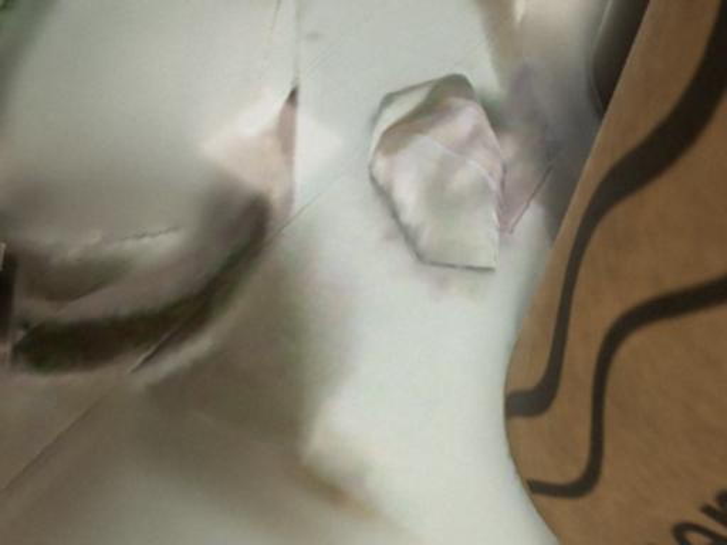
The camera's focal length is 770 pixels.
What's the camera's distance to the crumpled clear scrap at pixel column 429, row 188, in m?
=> 0.155m
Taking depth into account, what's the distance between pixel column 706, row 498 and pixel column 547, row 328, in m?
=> 0.030m
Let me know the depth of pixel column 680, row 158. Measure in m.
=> 0.065m
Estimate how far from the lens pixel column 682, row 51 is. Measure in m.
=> 0.063m
